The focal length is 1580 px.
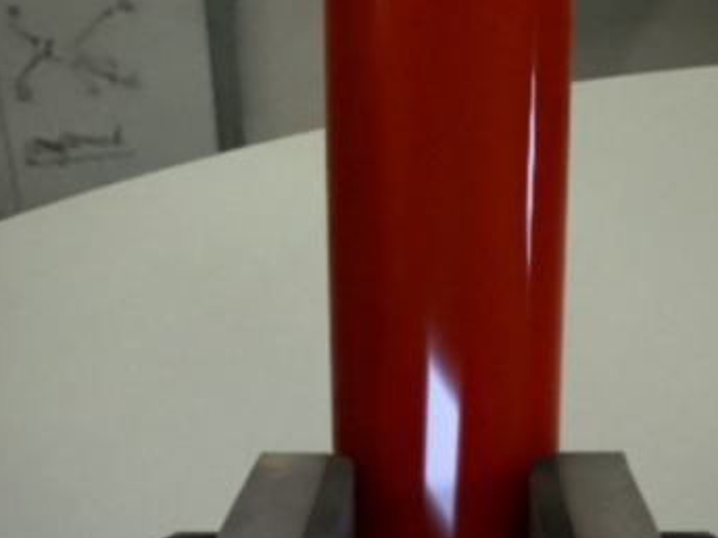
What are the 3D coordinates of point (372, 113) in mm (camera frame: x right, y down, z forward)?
(1, -10, 104)

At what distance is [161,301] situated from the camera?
368mm

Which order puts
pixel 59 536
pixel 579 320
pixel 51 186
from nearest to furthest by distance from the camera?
pixel 59 536 → pixel 579 320 → pixel 51 186

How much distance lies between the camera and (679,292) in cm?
36.4

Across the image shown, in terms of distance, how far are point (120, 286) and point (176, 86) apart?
805mm

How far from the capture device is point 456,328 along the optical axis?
0.103 metres

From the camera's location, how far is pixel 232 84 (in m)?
1.165

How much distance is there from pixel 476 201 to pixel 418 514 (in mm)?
21

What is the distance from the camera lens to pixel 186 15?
114.1cm

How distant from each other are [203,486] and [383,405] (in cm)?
21.2

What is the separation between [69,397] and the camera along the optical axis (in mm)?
338

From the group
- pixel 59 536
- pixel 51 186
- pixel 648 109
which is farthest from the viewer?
pixel 51 186

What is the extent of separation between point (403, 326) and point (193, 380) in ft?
0.792

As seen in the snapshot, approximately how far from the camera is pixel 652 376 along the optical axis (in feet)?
1.104

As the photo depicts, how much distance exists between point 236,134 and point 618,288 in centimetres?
83.7

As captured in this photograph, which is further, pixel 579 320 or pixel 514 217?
pixel 579 320

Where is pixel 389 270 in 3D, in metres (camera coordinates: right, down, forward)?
(0.002, 0.000, 0.104)

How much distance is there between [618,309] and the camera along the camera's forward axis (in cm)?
35.9

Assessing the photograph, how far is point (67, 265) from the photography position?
1.254 feet

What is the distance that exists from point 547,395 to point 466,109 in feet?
0.065

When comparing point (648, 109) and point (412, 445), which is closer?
point (412, 445)

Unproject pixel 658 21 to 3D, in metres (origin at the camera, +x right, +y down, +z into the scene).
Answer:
(0.232, -0.192, 1.219)

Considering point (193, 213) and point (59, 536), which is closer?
point (59, 536)
